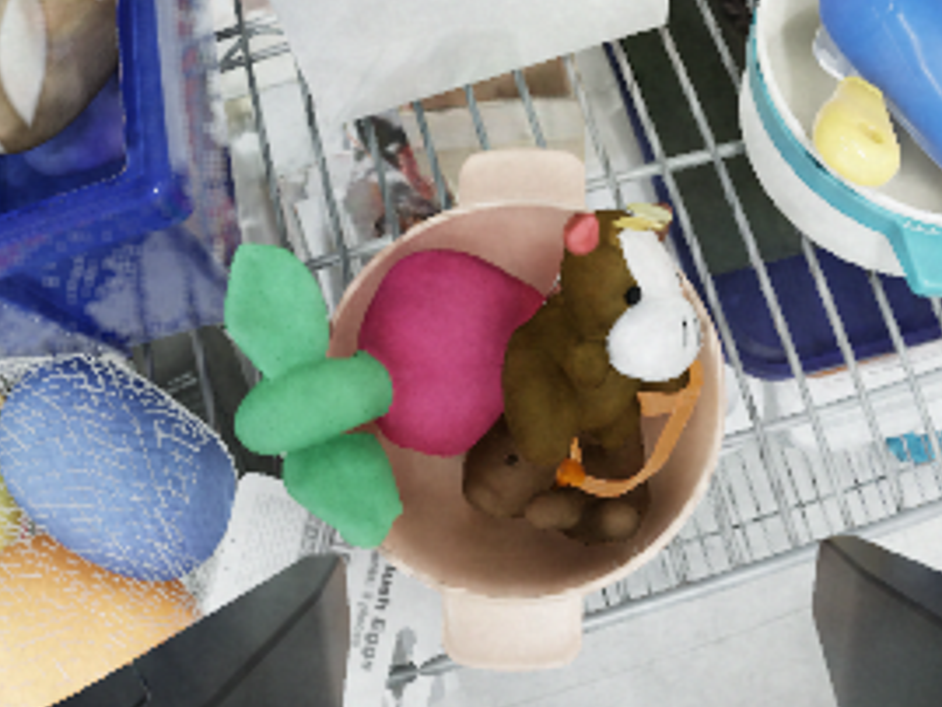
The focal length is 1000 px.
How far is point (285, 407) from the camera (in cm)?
26.3
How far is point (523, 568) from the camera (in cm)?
30.7
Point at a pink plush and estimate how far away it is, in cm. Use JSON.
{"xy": [428, 358], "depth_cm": 28.0}
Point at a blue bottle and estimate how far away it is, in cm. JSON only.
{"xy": [915, 5], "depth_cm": 28.1}
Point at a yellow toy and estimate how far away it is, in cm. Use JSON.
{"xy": [852, 152], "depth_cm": 26.7}
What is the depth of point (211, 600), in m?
0.29
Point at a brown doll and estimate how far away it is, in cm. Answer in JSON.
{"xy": [607, 257], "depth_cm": 25.8}
